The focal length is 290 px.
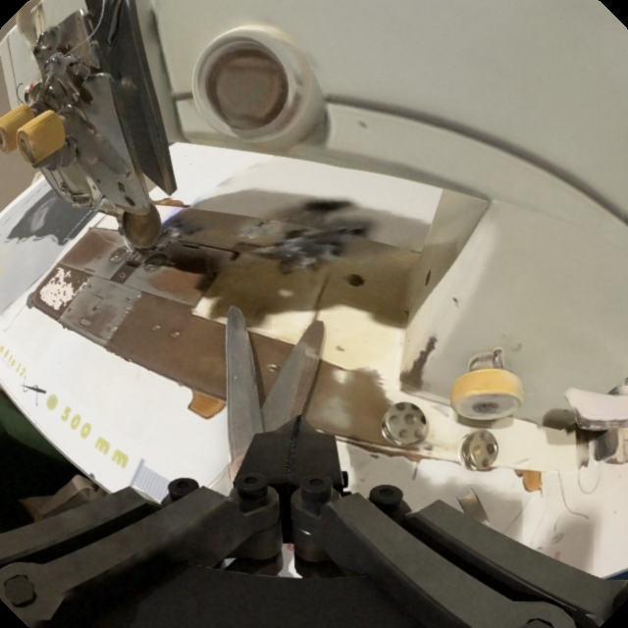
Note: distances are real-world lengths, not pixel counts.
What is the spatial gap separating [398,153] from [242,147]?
0.187 ft

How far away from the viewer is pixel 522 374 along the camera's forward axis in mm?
125

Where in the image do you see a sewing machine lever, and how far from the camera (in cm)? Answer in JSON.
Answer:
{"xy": [583, 404], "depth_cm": 8.2}

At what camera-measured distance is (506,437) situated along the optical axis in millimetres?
147

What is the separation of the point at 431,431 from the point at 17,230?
1.981 ft

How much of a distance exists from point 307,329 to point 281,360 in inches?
1.08

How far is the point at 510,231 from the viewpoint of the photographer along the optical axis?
3.22 inches

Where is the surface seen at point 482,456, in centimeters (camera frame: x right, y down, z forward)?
(9.5, 8.1, 13.3)

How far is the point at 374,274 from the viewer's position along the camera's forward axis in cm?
23.0

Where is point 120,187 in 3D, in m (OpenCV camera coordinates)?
(-0.094, -0.061, 0.111)

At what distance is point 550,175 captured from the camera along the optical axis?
2.41 inches

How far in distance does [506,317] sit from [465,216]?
0.153 feet

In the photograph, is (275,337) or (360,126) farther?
(275,337)

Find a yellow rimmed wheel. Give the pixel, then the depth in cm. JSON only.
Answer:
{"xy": [470, 395], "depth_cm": 11.2}

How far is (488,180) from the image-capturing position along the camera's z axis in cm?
7.3

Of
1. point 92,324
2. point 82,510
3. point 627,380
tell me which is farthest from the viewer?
point 92,324

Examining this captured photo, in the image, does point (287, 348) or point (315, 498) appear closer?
point (315, 498)

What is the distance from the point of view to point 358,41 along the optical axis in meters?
0.06

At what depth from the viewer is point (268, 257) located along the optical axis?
239 millimetres
